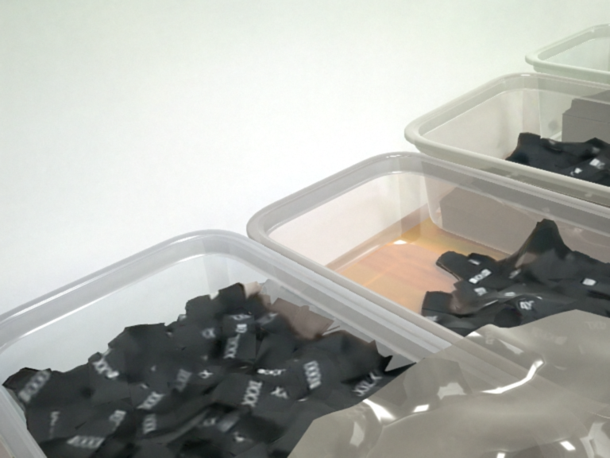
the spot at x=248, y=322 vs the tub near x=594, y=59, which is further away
the tub near x=594, y=59
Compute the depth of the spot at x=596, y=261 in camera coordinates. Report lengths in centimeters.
Around 27 cm.
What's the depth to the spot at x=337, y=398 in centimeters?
20 cm, roughly.
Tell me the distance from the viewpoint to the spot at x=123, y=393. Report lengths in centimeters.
It's about 22 cm away.
